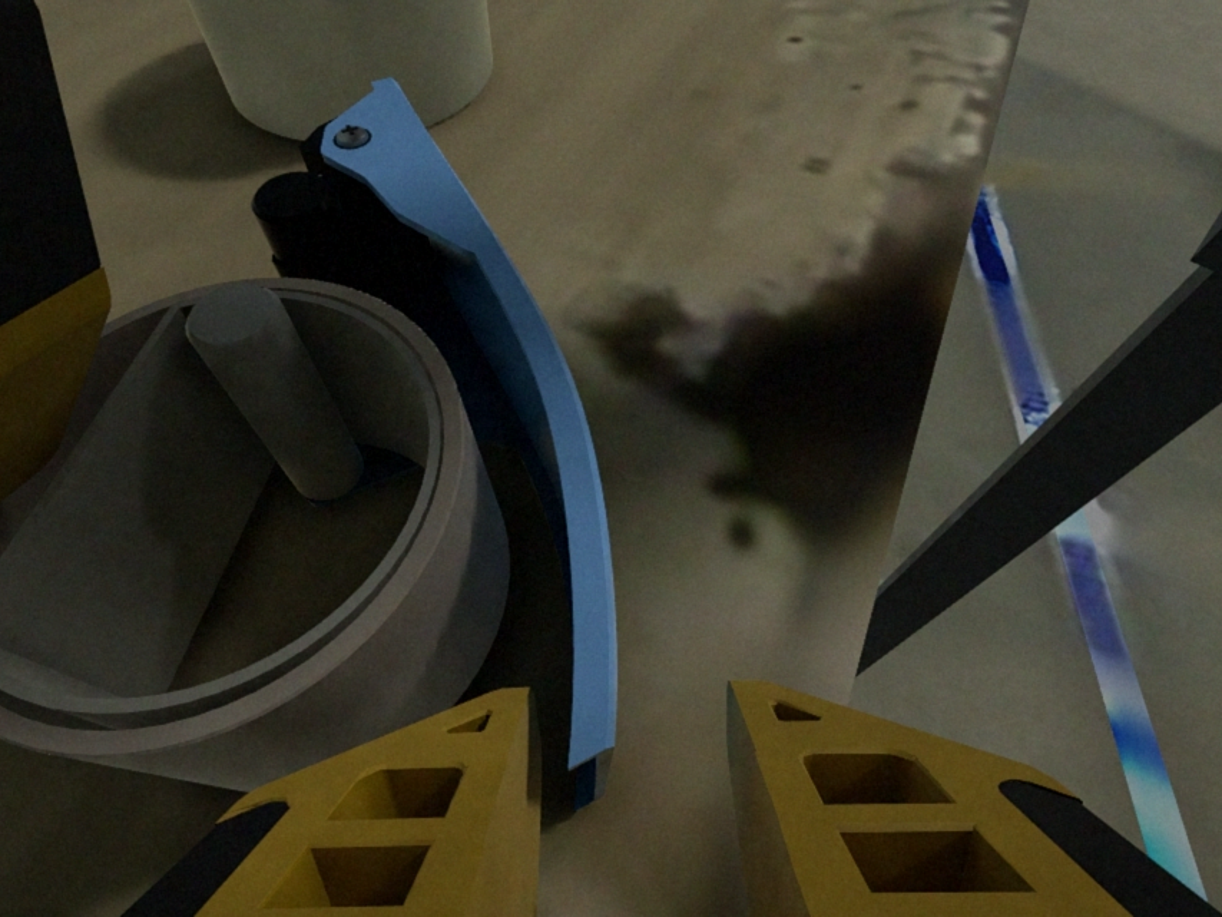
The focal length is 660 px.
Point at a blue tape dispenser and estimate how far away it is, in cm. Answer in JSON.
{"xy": [136, 599], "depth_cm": 11.7}
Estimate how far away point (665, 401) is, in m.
0.17
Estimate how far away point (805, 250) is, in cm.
20.4
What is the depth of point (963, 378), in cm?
112.3
